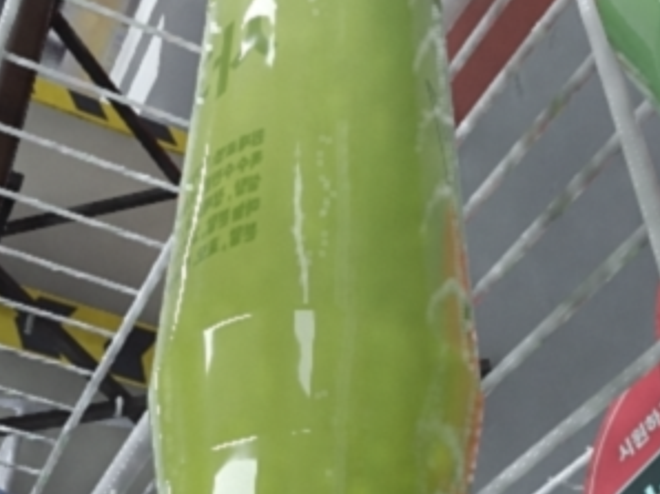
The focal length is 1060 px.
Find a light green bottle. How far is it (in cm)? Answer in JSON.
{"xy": [373, 406], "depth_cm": 10.7}
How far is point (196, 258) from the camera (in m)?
0.125
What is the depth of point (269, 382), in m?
0.108
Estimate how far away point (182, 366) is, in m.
0.116
